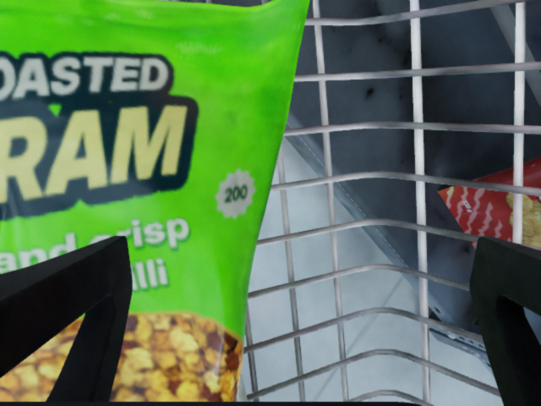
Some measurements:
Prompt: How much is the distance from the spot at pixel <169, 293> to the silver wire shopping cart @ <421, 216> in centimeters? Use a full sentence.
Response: Measured in 3D, the distance from the spot at pixel <169, 293> to the silver wire shopping cart @ <421, 216> is 12 cm.

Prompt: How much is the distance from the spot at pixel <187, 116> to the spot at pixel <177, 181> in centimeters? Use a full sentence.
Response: Measured in 3D, the distance from the spot at pixel <187, 116> to the spot at pixel <177, 181> is 2 cm.

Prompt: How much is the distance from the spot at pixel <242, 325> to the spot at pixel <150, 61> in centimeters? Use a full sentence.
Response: Measured in 3D, the distance from the spot at pixel <242, 325> to the spot at pixel <150, 61> is 9 cm.

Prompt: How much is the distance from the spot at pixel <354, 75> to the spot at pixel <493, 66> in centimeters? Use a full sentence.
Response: Measured in 3D, the distance from the spot at pixel <354, 75> to the spot at pixel <493, 66> is 6 cm.

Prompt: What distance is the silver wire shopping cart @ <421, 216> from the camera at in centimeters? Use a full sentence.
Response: Measured from the camera, the silver wire shopping cart @ <421, 216> is 25 cm away.

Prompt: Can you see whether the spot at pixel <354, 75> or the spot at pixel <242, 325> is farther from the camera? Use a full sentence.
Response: Out of the spot at pixel <354, 75> and the spot at pixel <242, 325>, the one further from the camera is the spot at pixel <354, 75>.

